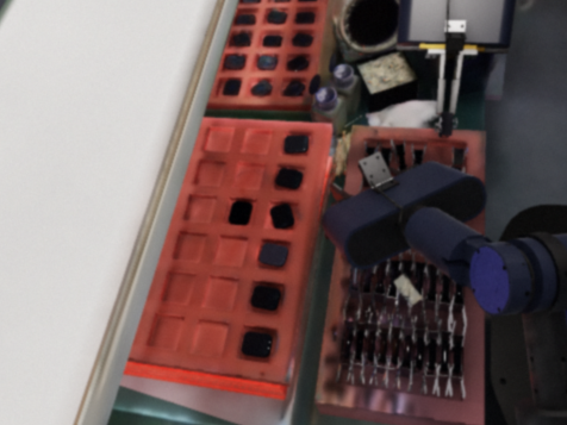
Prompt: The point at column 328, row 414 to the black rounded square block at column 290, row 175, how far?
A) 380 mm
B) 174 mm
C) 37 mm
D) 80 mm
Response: A)

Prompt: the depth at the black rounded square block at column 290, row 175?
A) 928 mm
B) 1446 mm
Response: A)

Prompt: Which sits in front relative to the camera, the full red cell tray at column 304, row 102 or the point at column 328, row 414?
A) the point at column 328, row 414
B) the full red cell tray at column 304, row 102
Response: A)

